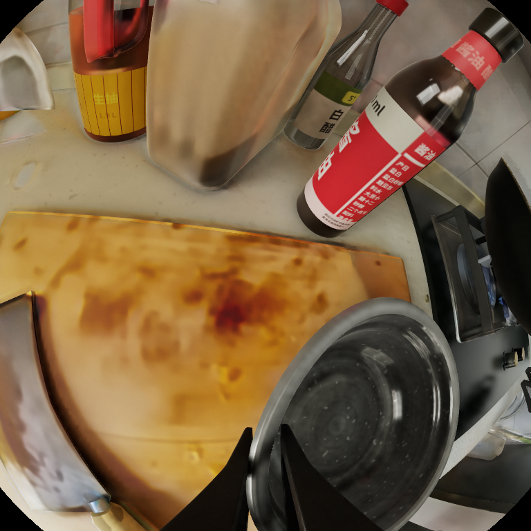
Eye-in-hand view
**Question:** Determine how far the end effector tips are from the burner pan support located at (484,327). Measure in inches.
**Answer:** 12.8 inches

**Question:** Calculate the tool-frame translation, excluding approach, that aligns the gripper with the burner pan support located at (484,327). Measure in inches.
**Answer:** 11.9 inches to the right, 1.2 inches down

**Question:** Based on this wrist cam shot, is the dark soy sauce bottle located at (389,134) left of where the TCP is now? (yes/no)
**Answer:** No

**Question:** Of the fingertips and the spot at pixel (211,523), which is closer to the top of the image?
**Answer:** The fingertips

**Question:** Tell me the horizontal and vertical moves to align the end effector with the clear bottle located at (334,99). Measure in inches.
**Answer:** 2.9 inches to the right, 9.1 inches up

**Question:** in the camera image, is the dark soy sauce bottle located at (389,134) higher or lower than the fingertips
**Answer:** Higher

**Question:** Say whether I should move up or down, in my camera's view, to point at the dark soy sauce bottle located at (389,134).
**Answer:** Up

